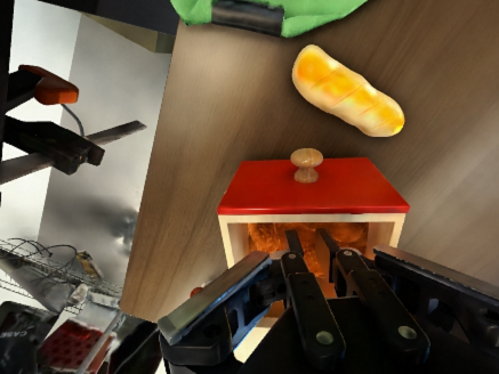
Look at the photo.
1. Longest visible extent of the yellow bread roll toy near (327, 88) in centimetres? Reply in plain English.
At full length, the yellow bread roll toy near (327, 88) measures close to 9.7 centimeters.
2. So which is further, the yellow bread roll toy near (327, 88) or the wooden box near (336, 201)? Reply in plain English.
Looking at the yellow bread roll toy near (327, 88) and the wooden box near (336, 201), the one further back is the yellow bread roll toy.
